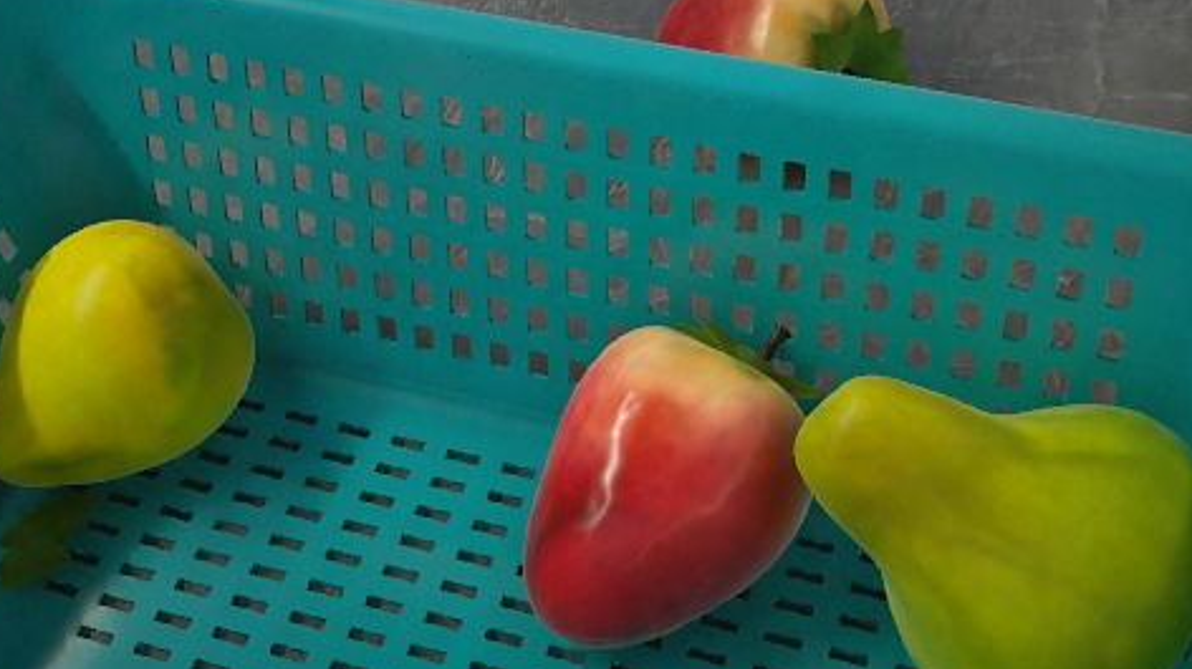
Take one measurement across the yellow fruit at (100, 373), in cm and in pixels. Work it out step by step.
Actual size: about 6.0 cm
Endpoints: (72, 234), (122, 476)
Size in the image = sqrt((122 - 72)^2 + (476 - 234)^2) = 247 px
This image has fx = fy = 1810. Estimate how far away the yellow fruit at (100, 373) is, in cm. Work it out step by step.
Distance = focal length * actual size / size in the image = 1810 * 6.0 / 247 = 44.0 cm
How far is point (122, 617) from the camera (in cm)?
42.6
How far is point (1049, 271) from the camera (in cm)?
39.5
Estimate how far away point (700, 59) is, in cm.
40.8
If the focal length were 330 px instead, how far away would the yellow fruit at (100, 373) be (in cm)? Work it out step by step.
Distance = focal length * actual size / size in the image = 330 * 6.0 / 247 = 8.0 cm
